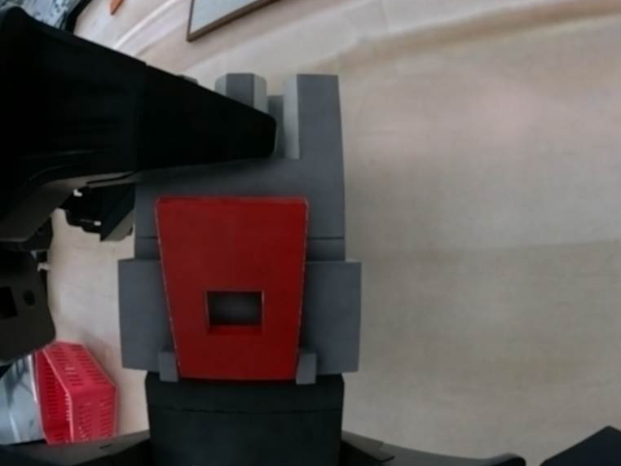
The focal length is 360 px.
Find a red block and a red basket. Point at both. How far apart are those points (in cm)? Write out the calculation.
Red block: at (213, 305), depth ≈ 8.4 cm
Red basket: at (86, 398), depth ≈ 25.3 cm
Gap in the image plane ≈ 21.5 cm
Depth gap = 25.3 - 8.4 = 16.9 cm
Total distance = √(gap in the image plane² + depth gap²) = √(21.5² + 16.9²) = 27.3 cm
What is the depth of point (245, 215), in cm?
6.4
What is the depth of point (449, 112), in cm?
13.5
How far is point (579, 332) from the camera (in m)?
0.088
